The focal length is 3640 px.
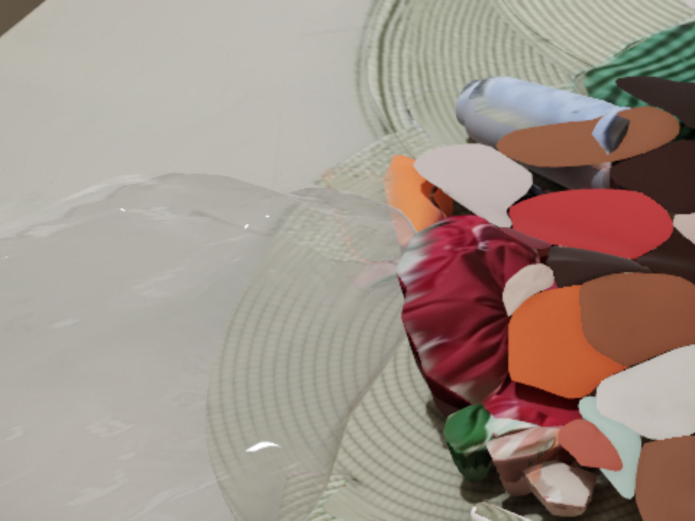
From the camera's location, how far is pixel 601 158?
2026mm

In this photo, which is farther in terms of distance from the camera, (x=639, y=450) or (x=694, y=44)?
(x=694, y=44)

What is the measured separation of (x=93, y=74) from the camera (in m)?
2.22

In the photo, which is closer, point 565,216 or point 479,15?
point 565,216

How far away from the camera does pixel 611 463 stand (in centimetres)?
188.3

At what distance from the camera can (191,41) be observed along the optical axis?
2.23m

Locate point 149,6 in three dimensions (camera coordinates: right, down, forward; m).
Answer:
(-0.122, -0.157, 2.256)

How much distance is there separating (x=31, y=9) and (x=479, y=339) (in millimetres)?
736

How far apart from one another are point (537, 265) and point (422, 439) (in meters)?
0.12

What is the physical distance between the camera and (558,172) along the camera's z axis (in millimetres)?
2054

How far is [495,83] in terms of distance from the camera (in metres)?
2.09

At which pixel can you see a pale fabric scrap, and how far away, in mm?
[514, 447], 1891 mm

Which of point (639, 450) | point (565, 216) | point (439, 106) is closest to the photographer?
point (639, 450)

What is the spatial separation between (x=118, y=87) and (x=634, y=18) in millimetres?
315

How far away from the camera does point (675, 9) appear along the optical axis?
218.0 centimetres

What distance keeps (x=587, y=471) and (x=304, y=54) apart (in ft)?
1.35

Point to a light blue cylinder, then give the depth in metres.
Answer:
(479,103), 2.085 metres

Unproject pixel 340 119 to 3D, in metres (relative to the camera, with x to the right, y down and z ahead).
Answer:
(-0.004, -0.084, 2.158)

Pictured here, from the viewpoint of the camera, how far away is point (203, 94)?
7.188 feet
